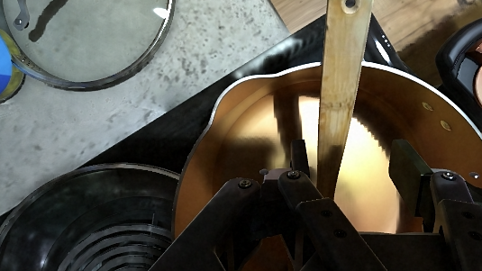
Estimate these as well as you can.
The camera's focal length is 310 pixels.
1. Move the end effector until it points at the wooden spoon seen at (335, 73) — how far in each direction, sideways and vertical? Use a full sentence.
In the wrist camera view, aligning the jaws with the wooden spoon seen at (335, 73) takes a move of 0.1 centimeters left and 3.4 centimeters up.
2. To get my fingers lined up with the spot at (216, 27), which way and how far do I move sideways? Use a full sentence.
The left-right offset of the spot at (216, 27) with respect to the end effector is 11.8 centimeters left.
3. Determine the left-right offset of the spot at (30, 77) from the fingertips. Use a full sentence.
The side offset from the fingertips to the spot at (30, 77) works out to 35.3 centimeters left.
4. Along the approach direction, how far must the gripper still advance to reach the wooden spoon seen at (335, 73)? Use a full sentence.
The axial distance from the jaws to the wooden spoon seen at (335, 73) is 4.6 centimeters.
